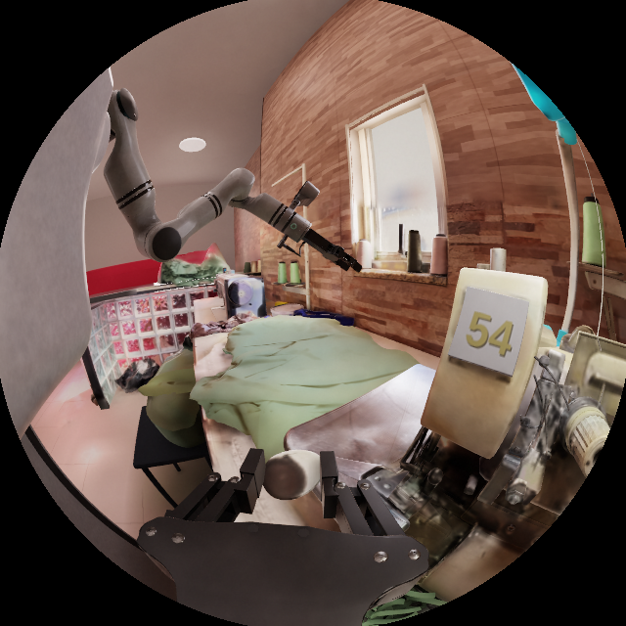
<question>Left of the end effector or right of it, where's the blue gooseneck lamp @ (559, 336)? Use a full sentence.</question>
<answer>Aligning the TCP with the blue gooseneck lamp @ (559, 336) requires a shift to the right.</answer>
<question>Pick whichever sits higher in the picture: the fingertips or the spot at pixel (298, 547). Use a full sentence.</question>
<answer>The fingertips are higher in the picture.</answer>
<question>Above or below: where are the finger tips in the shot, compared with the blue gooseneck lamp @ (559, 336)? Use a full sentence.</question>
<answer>The finger tips appear below the blue gooseneck lamp @ (559, 336) in the shot.</answer>
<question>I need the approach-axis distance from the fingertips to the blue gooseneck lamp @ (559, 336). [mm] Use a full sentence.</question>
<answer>For the fingertips to be even with the blue gooseneck lamp @ (559, 336), the arm must advance 9 millimetres.</answer>
